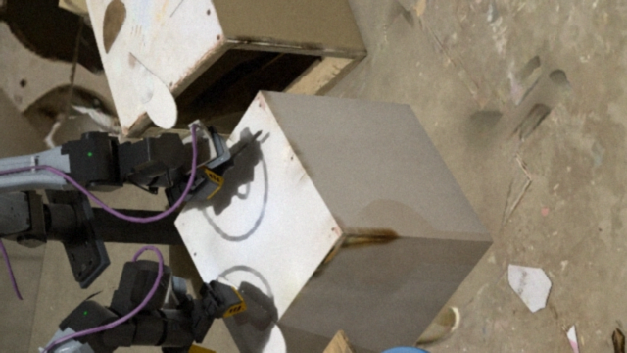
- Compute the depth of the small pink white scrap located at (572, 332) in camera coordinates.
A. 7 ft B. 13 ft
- B. 13 ft
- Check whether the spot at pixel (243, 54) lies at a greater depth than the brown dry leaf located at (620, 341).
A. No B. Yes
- B. Yes
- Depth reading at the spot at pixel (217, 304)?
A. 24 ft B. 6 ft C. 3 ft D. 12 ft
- D. 12 ft
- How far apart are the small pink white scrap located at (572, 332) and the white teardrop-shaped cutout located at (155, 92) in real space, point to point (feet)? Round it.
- 3 ft
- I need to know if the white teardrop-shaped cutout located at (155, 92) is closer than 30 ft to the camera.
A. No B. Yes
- B. Yes
